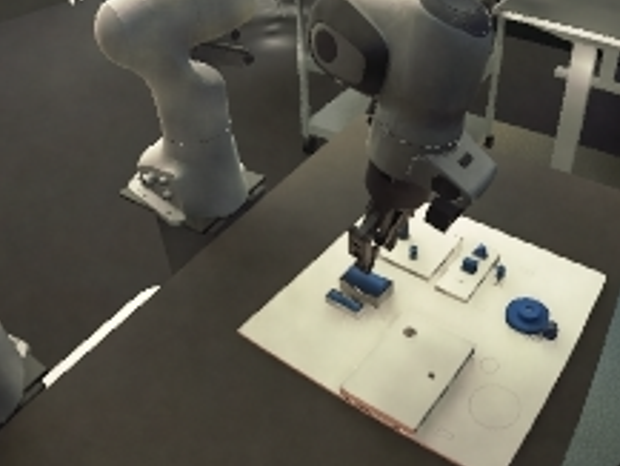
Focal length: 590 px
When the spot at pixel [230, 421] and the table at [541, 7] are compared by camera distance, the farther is the table at [541, 7].
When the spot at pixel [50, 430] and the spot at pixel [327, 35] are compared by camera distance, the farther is the spot at pixel [50, 430].
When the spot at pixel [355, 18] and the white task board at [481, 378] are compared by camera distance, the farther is the white task board at [481, 378].
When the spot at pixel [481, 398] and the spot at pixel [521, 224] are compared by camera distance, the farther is the spot at pixel [521, 224].
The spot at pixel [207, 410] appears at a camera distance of 27 inches.
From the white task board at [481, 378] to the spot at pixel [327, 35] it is 18 inches.
